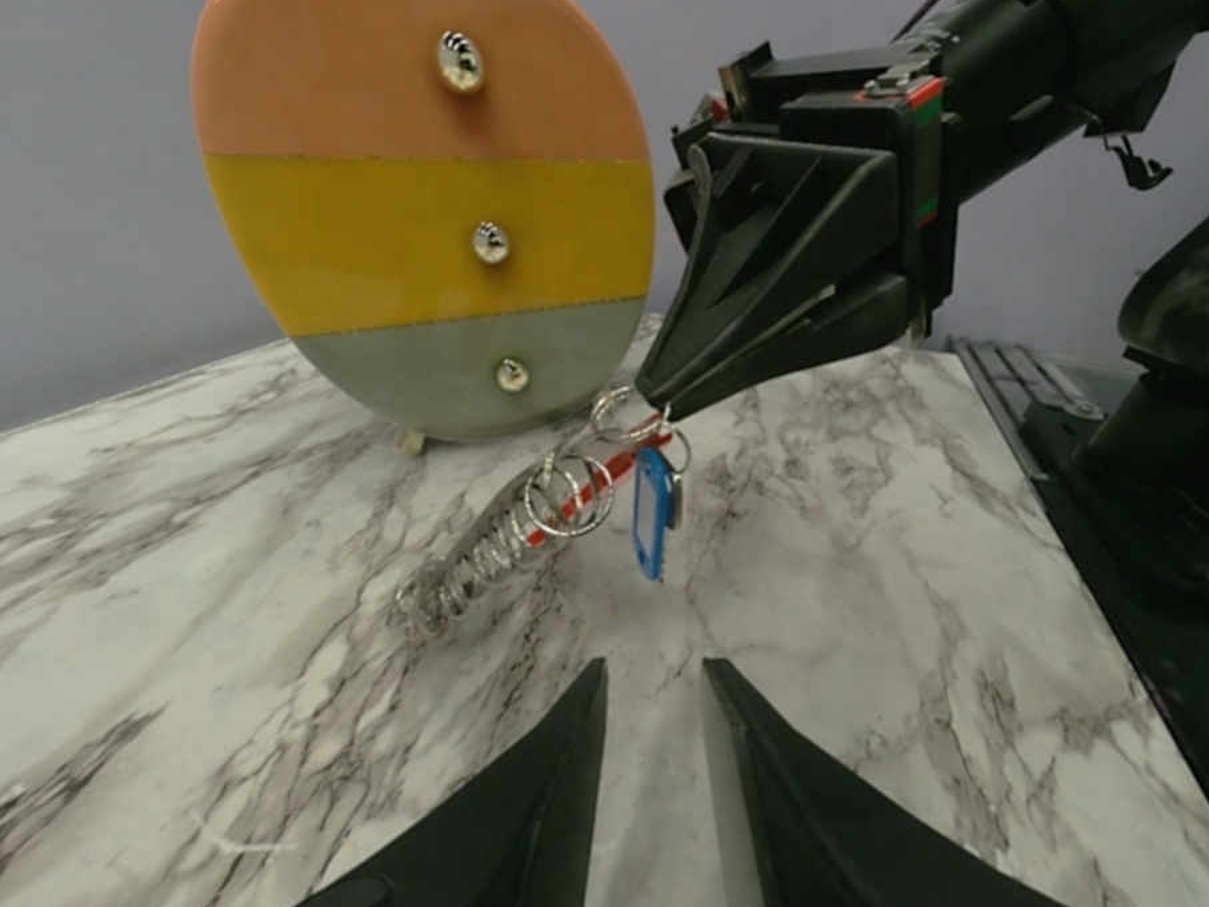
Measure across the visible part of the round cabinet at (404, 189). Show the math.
Physical span ≈ 22.2 cm
Opposite edges: (223, 224), (649, 143)
Span in the image = √((649 − 223)² + (224 − 143)²) = 434 px
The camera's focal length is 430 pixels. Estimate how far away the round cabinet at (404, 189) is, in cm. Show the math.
Depth = focal length × physical span ÷ span in the image = 430 × 22.2 ÷ 434 = 22.0 cm
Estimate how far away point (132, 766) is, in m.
0.15
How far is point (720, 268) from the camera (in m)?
0.14
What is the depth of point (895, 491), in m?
0.29
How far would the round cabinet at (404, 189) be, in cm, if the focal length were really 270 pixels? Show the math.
Depth = focal length × physical span ÷ span in the image = 270 × 22.2 ÷ 434 = 13.8 cm
